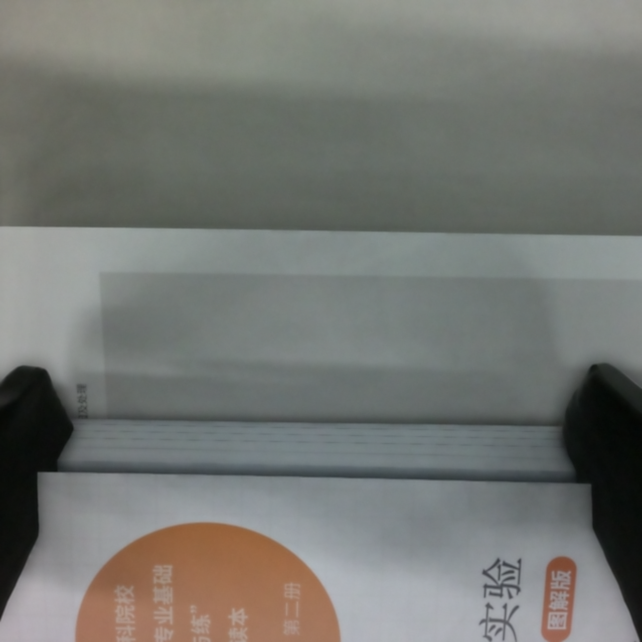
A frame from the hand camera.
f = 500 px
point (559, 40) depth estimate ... 15.4 cm.
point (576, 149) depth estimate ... 15.9 cm.
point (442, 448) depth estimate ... 10.3 cm.
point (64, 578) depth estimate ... 9.5 cm.
